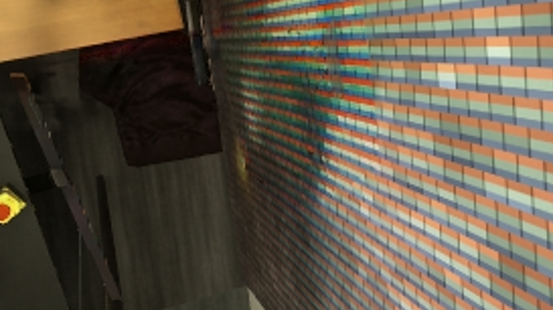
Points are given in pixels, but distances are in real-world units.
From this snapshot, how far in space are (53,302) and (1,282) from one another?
146mm

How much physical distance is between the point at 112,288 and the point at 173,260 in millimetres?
1223

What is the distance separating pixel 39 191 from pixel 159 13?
1140 millimetres

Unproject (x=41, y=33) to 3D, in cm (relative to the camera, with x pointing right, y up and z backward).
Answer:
(-56.0, 28.9, -121.5)

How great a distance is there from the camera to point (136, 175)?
2.232 meters

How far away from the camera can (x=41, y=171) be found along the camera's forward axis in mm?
2100

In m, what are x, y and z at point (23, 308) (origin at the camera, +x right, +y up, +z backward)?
(-0.687, -0.399, -1.479)

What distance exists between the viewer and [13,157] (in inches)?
54.23

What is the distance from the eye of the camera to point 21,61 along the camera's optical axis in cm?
199.0

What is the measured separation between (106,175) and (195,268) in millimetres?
575

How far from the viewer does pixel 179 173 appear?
2.293 m

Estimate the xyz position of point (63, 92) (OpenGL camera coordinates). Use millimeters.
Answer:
(-851, 256, -2065)

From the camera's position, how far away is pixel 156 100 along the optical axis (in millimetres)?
2127

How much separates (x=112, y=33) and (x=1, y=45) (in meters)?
0.244

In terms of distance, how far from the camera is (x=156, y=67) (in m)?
2.126

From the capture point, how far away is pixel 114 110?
2126 millimetres

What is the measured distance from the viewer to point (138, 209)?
2.265 metres
